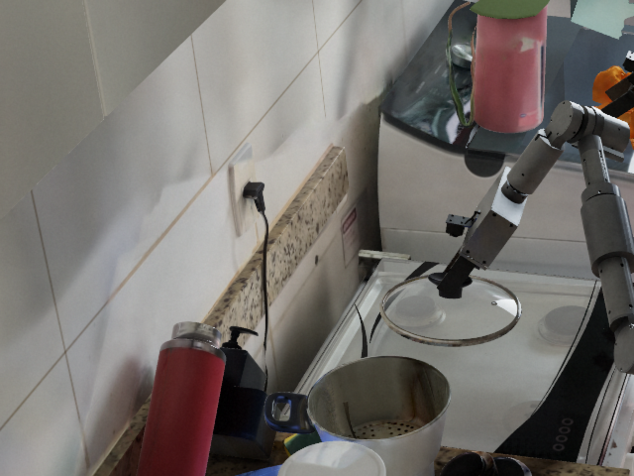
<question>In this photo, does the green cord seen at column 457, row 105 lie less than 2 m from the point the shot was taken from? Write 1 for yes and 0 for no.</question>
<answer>0</answer>
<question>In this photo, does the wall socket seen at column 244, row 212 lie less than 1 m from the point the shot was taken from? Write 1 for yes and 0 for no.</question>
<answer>0</answer>
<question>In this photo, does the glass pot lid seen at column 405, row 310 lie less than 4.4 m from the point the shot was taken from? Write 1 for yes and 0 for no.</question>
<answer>1</answer>
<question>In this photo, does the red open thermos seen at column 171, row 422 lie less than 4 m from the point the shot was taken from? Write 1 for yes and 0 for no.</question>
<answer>1</answer>
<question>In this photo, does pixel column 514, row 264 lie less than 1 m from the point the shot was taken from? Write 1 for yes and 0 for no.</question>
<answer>0</answer>
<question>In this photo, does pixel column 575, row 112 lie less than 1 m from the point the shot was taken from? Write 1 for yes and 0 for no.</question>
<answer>0</answer>
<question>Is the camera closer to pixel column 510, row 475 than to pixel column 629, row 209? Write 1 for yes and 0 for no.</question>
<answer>1</answer>
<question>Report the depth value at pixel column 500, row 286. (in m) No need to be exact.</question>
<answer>2.4 m</answer>
